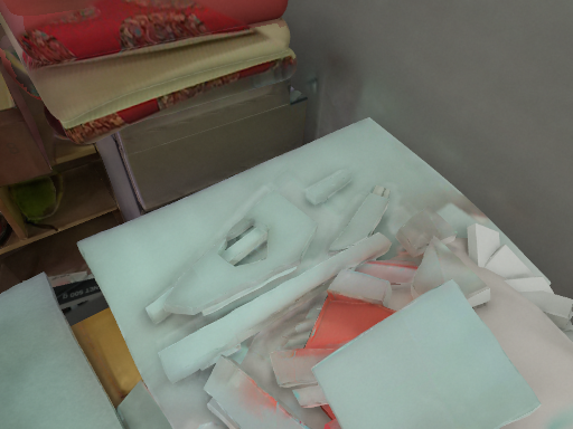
Along the camera's viewing axis, point (202,37) is 55.1 cm out.
Along the camera's viewing axis, point (561,288) is 63.8 cm out.
The depth offset of point (363,144) relative to the cream quilt at (86,83) is 12.9 cm.
As the crow flies, the red quilt at (158,103) to the cream quilt at (86,83) is 9.5 cm.
Of point (186,377) and the red quilt at (158,103), the one farther from the camera is the red quilt at (158,103).
